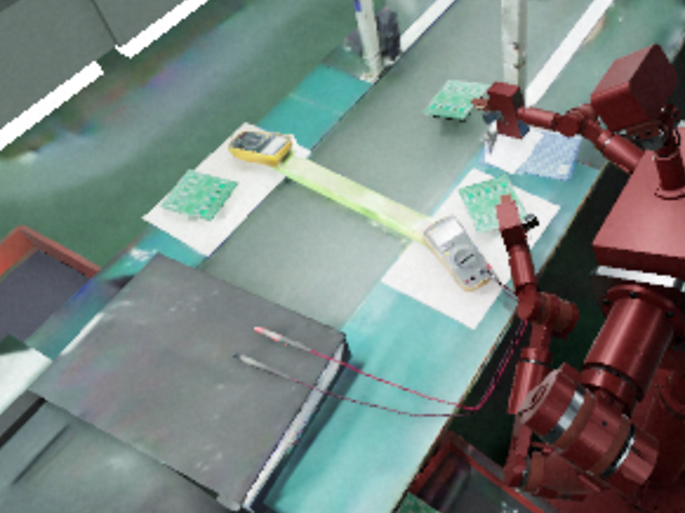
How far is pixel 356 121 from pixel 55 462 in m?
1.06

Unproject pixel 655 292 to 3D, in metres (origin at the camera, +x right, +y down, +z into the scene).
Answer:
(0.436, 0.052, 0.890)

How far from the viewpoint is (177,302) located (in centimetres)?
155.3

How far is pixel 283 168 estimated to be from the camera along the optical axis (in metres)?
1.81

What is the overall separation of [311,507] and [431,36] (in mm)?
1417

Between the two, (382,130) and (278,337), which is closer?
(278,337)

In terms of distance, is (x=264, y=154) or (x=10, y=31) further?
(x=264, y=154)

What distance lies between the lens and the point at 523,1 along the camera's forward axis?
1488 millimetres

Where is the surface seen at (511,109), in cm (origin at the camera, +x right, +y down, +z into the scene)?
(42.2, -36.5, 162.9)

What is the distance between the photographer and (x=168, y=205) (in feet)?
5.90

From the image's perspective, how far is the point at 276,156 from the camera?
5.845 feet

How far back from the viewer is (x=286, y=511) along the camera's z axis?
1.33 metres

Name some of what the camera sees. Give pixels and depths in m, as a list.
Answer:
- dark grey slab (161, 325): 1.526 m

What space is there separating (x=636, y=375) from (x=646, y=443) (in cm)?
8.7

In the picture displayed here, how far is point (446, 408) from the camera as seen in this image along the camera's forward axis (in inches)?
53.89

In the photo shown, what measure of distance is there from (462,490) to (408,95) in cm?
107.7

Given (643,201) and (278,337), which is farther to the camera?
(278,337)

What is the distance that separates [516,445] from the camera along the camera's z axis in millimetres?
1169
